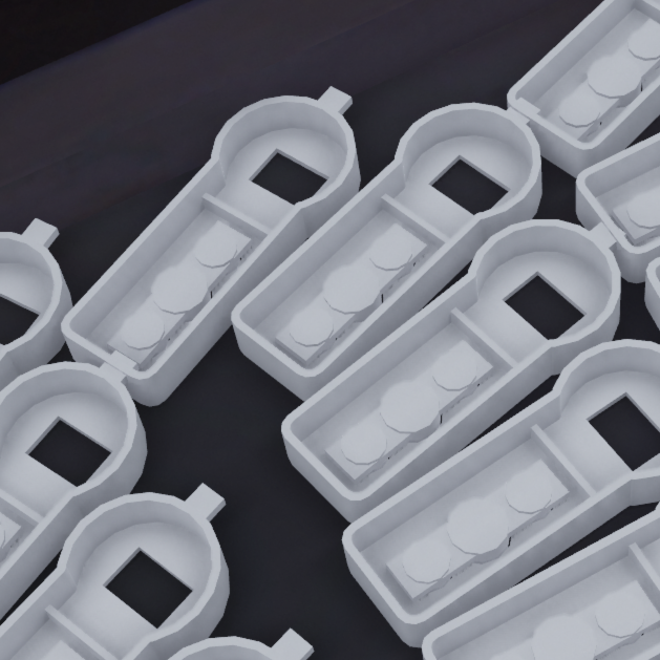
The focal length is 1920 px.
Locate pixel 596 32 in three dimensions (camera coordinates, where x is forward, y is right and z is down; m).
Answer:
(0.300, 0.042, -0.047)

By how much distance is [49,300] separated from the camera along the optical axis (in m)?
0.287

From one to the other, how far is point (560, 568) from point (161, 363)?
0.064 meters

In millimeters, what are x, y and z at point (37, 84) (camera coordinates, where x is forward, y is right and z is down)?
(294, -45, -37)

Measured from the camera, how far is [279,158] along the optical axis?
29.9 centimetres

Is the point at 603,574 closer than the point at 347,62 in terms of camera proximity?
Yes

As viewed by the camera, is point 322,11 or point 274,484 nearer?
point 274,484

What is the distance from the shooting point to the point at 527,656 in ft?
0.810

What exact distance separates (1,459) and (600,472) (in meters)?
0.084

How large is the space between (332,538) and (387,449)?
0.57 inches

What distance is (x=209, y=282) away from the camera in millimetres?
283

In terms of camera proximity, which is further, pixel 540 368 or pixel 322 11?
pixel 322 11

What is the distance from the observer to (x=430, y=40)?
30.3 centimetres

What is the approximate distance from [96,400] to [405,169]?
58mm

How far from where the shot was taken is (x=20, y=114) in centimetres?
29.1

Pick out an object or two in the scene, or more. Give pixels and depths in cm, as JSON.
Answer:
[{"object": "plastic cover", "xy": [423, 231], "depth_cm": 28.4}]

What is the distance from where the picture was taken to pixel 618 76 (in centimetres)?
29.5

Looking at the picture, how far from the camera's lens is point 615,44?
302 millimetres
